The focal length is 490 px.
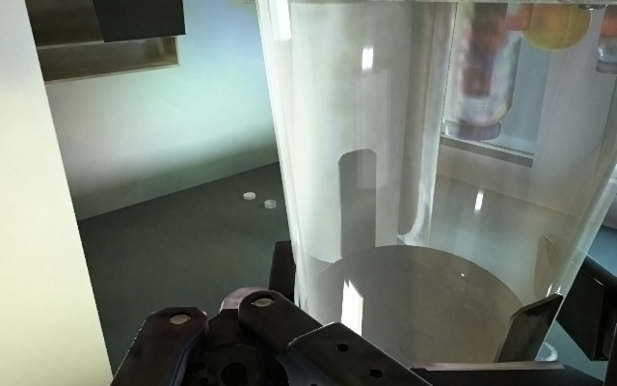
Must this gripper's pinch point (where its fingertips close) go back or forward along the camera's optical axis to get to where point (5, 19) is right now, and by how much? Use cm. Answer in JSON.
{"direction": "forward", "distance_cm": 119.3}

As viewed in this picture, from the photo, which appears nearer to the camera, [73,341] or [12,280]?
[12,280]

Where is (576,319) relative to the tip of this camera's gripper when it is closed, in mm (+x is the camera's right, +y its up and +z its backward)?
(39, -14, 35)

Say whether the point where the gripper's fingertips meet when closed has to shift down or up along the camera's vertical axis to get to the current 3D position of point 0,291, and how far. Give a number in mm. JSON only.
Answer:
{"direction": "down", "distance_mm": 293}

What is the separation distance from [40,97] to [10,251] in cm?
49.2

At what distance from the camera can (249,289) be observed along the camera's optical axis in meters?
0.131

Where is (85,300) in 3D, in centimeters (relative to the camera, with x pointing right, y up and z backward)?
(-79.8, -38.4, -175.7)

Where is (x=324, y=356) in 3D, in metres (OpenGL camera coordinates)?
(0.003, -0.029, -0.087)

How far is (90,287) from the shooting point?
1754 mm

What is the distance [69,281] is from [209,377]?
180.2cm

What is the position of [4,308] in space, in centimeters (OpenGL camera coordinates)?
(-98.0, -37.1, -158.4)

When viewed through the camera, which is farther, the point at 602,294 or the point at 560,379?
the point at 602,294

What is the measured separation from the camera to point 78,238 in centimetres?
167.6

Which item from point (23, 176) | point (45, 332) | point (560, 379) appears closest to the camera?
point (560, 379)

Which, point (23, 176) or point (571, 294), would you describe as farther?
point (23, 176)

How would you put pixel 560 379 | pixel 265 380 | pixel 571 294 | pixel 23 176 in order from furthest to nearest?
pixel 23 176
pixel 571 294
pixel 265 380
pixel 560 379

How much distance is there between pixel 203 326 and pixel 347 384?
3.9 cm

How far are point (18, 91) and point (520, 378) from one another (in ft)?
5.387

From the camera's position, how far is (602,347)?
126 millimetres

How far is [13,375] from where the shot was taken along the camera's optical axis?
1.665 meters

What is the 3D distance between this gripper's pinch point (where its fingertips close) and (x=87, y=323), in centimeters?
187.8

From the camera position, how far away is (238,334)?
112 mm

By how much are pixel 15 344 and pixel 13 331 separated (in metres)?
0.053

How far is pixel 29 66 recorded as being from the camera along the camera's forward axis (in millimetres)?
1433

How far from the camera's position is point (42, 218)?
5.187 feet

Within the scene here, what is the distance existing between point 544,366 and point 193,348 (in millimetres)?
70

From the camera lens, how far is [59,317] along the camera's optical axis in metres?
1.713
